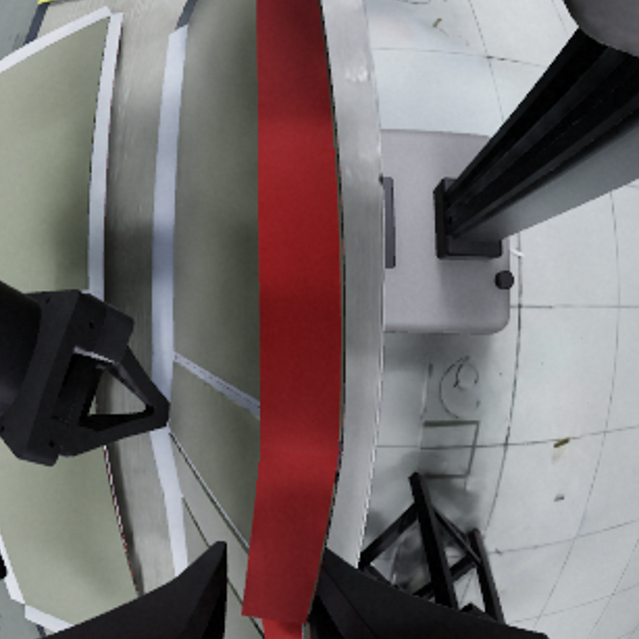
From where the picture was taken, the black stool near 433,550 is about 67.7 cm away.
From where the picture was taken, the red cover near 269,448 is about 6.9 cm away.
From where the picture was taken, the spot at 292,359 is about 6.9 cm away.
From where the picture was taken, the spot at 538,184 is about 34.6 cm away.
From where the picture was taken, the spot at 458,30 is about 93.9 cm away.
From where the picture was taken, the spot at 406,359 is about 99.7 cm away.
